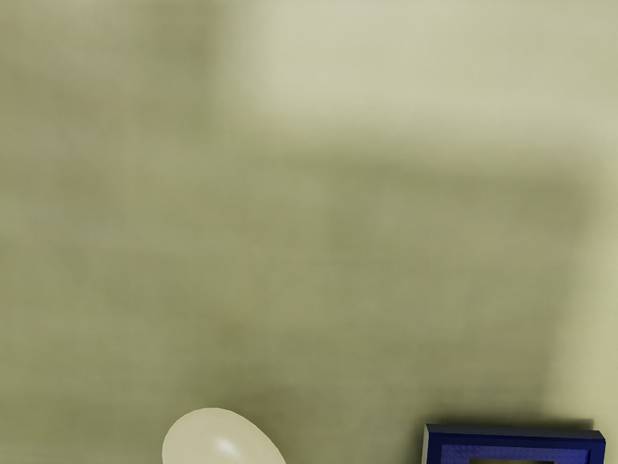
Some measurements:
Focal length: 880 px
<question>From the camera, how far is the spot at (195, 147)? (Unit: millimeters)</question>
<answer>Maybe 112 mm.</answer>
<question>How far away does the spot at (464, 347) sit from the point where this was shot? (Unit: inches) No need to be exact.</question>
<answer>About 5 in.</answer>
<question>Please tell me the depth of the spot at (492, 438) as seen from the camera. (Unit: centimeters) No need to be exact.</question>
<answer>It's roughly 13 cm from the lens.</answer>
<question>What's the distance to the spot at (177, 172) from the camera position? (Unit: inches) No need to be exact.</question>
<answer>The camera is 4 in from the spot at (177, 172).</answer>
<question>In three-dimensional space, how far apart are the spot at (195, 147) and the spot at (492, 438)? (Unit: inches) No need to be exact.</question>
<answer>Estimated: 2 in.</answer>
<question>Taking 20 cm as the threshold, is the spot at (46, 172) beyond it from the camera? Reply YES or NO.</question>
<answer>NO.</answer>
